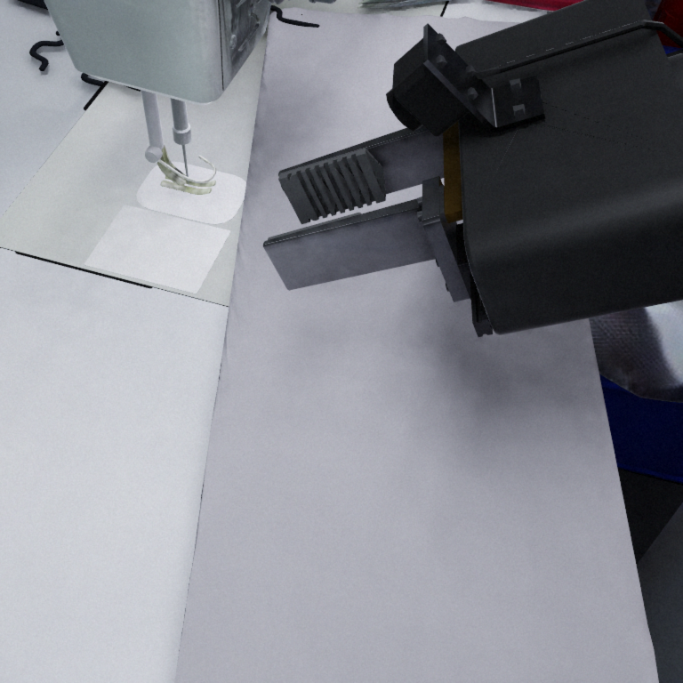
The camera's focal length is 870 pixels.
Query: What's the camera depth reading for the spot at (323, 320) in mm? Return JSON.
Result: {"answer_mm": 411}
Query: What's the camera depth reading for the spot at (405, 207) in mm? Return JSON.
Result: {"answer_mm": 308}
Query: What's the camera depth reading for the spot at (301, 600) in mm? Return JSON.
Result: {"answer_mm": 326}
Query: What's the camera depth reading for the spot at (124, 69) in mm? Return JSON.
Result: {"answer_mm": 374}
